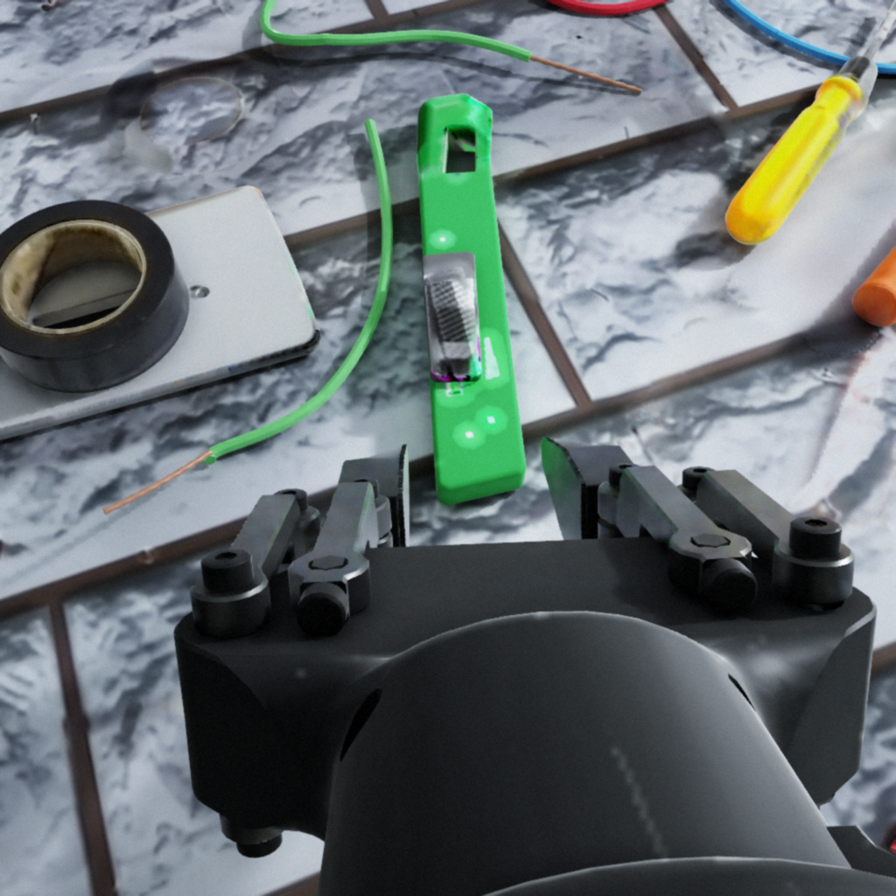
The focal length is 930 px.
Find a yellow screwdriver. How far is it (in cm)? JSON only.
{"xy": [786, 160], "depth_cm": 29.0}
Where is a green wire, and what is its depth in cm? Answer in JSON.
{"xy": [514, 51], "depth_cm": 33.0}
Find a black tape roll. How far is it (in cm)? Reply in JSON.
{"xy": [151, 304], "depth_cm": 25.8}
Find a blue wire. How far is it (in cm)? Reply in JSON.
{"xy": [761, 26], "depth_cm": 34.2}
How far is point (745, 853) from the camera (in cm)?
6.2
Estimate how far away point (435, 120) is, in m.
0.308
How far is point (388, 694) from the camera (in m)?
0.094
